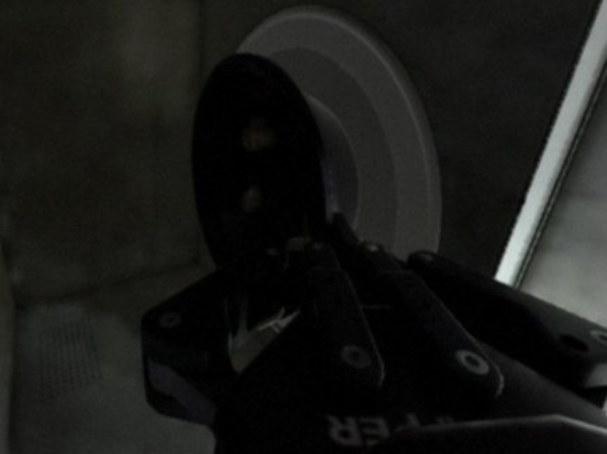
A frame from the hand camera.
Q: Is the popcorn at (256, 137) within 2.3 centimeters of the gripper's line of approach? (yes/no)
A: No.
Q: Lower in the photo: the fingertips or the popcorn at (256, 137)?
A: In the photo, the fingertips appear lower than the popcorn at (256, 137).
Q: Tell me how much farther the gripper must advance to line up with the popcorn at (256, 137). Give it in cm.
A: The popcorn at (256, 137) is 10.8 centimeters ahead.
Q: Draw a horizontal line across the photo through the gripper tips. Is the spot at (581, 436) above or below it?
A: The spot at (581, 436) appears below the gripper tips in the photo.
